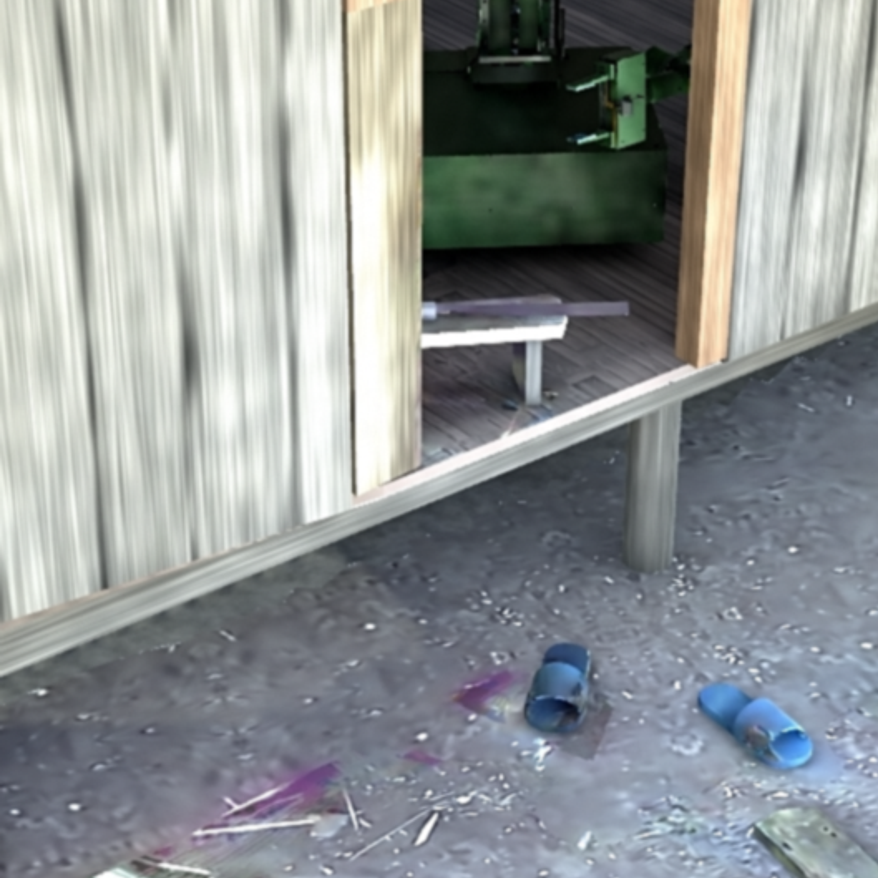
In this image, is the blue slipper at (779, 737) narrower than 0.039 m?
No.
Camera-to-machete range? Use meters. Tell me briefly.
The machete is at a depth of 4.3 m.
